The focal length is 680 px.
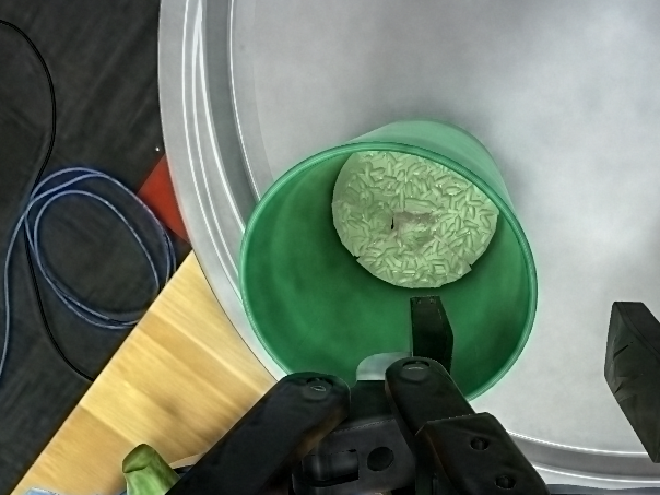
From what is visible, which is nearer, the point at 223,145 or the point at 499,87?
the point at 499,87

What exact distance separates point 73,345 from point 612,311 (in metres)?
1.24

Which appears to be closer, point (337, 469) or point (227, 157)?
point (337, 469)

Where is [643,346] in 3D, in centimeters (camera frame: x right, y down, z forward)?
(6.6, 2.1, 14.0)

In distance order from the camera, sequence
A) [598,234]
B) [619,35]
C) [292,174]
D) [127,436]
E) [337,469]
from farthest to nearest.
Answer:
[127,436]
[598,234]
[619,35]
[292,174]
[337,469]

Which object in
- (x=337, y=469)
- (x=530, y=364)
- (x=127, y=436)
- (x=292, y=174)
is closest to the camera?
(x=337, y=469)

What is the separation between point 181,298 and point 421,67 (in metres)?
0.14

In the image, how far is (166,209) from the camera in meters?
1.13

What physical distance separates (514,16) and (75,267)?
1114 millimetres

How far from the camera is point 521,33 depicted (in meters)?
0.22

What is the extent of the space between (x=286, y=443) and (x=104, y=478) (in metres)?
0.26

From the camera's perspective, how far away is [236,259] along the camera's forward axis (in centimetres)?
26.7

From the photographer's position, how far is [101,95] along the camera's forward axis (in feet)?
3.58

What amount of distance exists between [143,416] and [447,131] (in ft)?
0.65

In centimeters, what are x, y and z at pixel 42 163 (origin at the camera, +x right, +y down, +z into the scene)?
(-46.9, -13.7, 115.5)

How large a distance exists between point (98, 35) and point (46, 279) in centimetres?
43.3

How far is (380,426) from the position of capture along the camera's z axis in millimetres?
121

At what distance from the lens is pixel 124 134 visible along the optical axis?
1.10 meters

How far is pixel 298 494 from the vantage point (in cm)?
12.5

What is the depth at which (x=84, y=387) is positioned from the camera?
130.0cm

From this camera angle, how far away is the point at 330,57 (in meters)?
0.24

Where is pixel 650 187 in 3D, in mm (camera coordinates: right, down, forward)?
(111, -21, 229)

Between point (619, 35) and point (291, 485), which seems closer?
point (291, 485)
